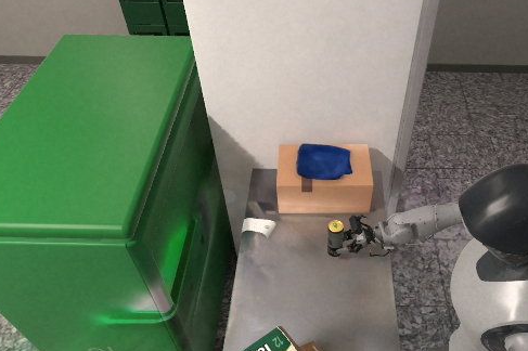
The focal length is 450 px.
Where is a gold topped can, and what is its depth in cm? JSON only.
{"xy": [336, 228], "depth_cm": 160.3}
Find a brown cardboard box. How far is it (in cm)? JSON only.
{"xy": [299, 193], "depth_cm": 180.9}
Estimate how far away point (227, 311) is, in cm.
255.6
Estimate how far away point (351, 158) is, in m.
1.879
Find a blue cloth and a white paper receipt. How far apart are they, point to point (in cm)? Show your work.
Blue cloth: at (323, 167), depth ≈ 179.8 cm
White paper receipt: at (259, 223), depth ≈ 183.5 cm
Gap in the image plane ≈ 34.3 cm
Depth gap = 183.5 - 179.8 = 3.7 cm
Distance = sqrt(gap in the image plane^2 + depth gap^2) = sqrt(34.3^2 + 3.7^2) = 34.5 cm
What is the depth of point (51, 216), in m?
1.328
